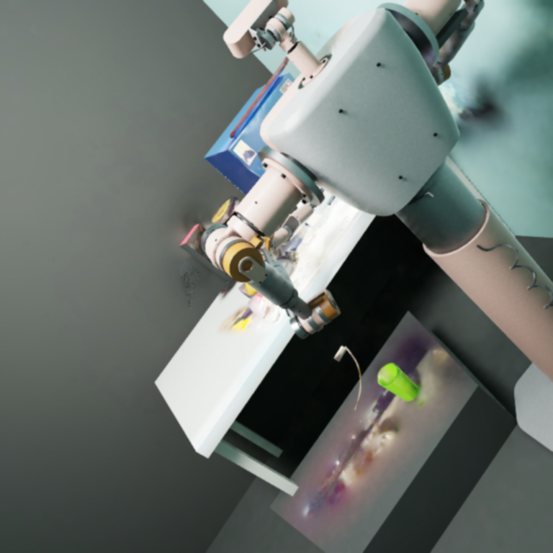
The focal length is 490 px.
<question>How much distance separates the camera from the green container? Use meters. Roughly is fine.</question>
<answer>1.7</answer>
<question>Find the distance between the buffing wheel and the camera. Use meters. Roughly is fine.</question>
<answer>1.9</answer>
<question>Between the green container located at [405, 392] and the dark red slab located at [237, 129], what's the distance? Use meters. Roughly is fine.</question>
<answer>1.1</answer>
